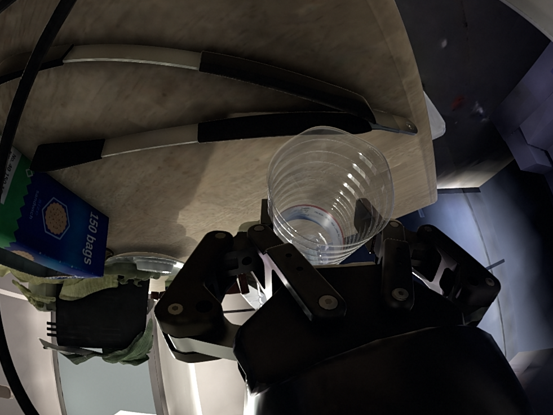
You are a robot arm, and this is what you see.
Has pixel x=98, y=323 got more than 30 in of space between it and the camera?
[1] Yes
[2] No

[2]

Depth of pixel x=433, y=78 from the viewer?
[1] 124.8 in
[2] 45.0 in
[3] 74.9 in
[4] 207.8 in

[2]

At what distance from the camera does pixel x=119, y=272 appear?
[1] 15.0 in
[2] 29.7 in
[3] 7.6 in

[1]

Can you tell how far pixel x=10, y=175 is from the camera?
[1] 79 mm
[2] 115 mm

[2]

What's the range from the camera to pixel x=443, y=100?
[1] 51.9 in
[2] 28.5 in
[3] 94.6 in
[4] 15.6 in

[1]

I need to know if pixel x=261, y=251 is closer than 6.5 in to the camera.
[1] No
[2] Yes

[2]

